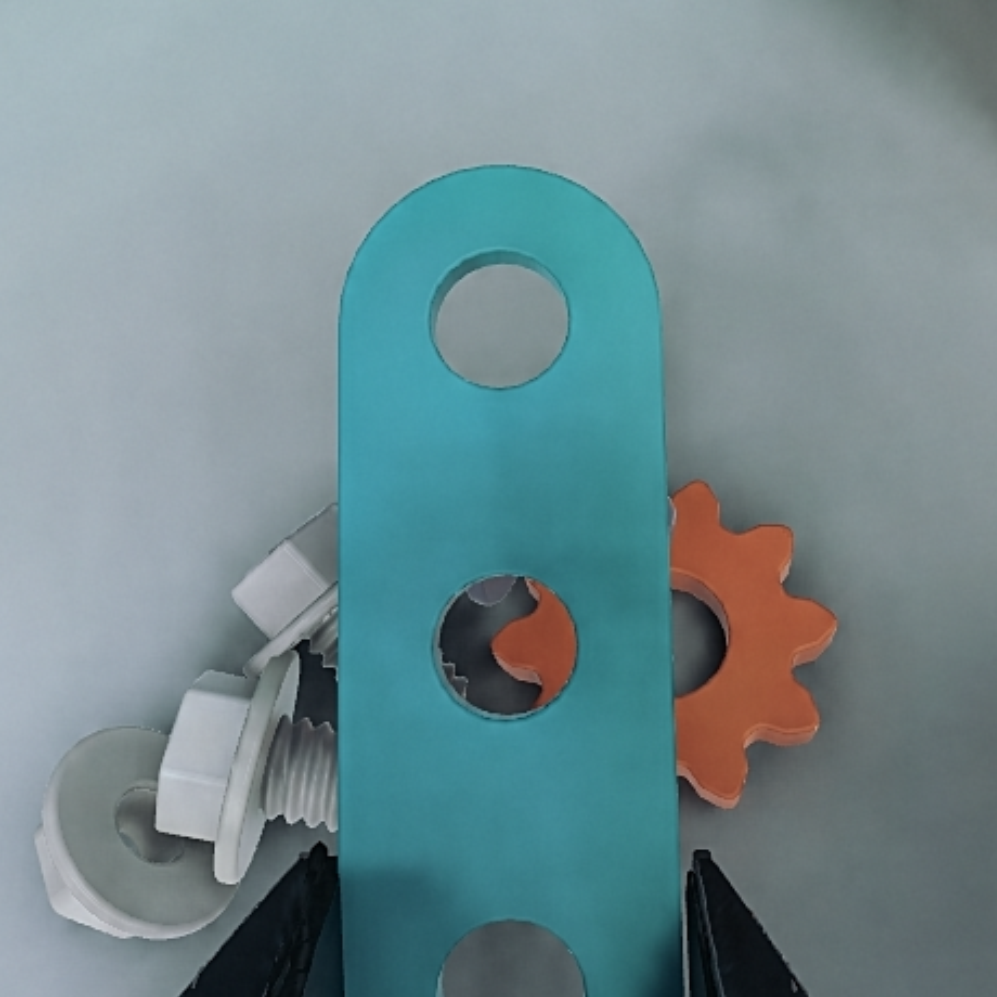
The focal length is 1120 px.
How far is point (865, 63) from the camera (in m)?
0.242
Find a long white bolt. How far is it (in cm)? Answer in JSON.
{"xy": [267, 764], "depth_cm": 16.1}
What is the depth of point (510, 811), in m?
0.116
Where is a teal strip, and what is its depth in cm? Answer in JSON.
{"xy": [532, 805], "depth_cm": 11.6}
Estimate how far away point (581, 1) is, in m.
0.257
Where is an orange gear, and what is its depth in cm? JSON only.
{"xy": [716, 746], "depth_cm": 17.1}
